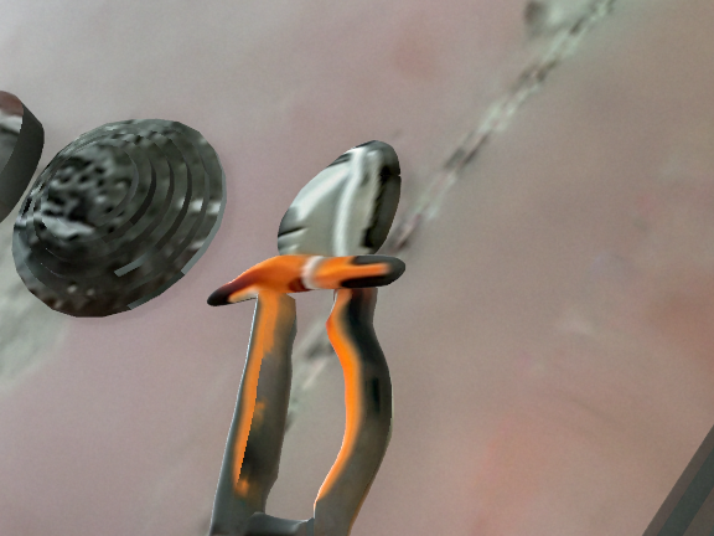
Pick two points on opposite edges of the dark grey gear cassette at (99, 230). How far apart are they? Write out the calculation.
Real size ≈ 11.6 cm
Endpoints: (27, 288), (210, 143)
Size in the image = √((210 - 27)² + (288 - 143)²) = 233 px
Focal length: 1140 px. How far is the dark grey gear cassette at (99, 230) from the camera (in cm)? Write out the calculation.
Depth = focal length × real size / size in the image = 1140 × 11.6 / 233 = 56.8 cm
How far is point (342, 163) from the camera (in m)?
0.55
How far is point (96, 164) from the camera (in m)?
0.56
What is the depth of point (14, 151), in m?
0.60
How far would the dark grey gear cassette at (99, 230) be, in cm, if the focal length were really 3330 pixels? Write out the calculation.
Depth = focal length × real size / size in the image = 3330 × 11.6 / 233 = 165.8 cm
